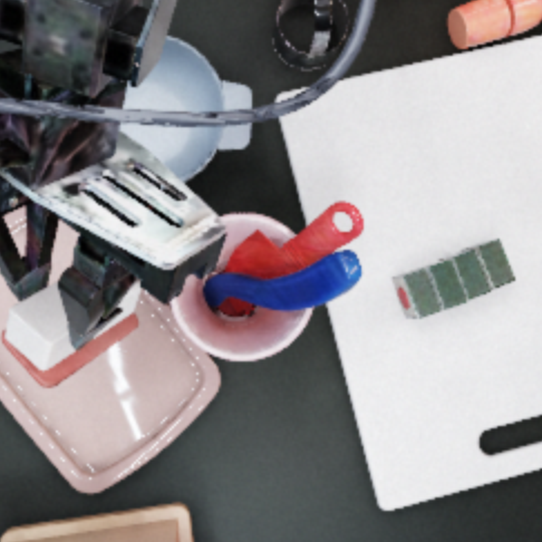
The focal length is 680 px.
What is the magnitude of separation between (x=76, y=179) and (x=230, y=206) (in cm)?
29.2

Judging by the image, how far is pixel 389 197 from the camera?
574 mm

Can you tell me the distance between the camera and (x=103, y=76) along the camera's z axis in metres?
0.242

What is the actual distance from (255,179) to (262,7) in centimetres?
14.9

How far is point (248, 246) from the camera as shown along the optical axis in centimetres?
49.2

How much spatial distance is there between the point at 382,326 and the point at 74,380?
25.6 cm

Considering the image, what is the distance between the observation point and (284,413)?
567 millimetres

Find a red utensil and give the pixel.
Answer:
[322,244]

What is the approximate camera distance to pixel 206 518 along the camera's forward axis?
1.826 ft

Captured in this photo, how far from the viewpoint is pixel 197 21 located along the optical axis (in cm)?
57.1

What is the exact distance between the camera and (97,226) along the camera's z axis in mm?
263

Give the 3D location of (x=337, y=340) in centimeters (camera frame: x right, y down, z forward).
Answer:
(5.5, 5.7, 56.6)

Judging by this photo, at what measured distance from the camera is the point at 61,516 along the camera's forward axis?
1.785ft

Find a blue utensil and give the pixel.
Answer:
(313, 282)

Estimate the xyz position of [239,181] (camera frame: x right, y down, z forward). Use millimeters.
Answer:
(-27, -76, 570)
